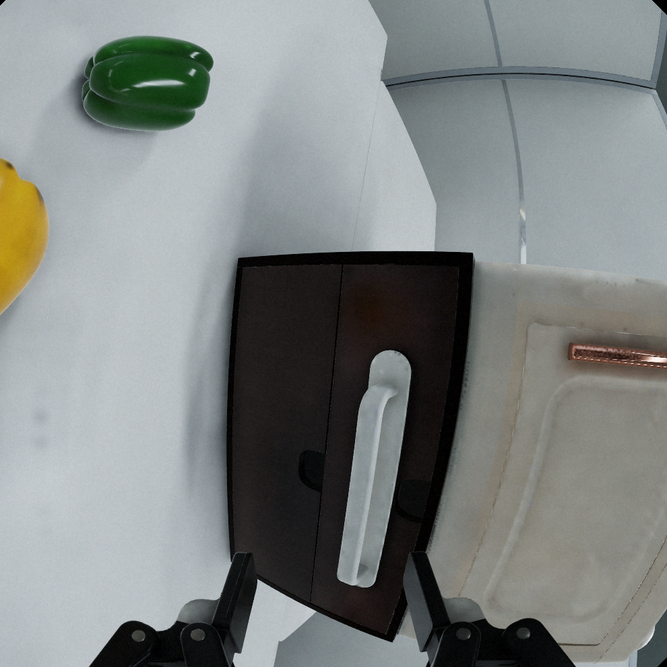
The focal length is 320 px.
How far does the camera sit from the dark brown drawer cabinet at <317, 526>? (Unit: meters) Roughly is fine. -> 0.24 meters.
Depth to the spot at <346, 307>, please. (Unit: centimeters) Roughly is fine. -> 23 centimeters.
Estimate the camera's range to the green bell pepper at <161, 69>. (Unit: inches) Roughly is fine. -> 5 inches.
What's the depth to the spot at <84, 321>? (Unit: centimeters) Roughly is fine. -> 17 centimeters.
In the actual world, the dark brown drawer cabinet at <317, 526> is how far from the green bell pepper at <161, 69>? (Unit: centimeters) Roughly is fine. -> 35 centimeters.
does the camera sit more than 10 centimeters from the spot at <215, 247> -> Yep.
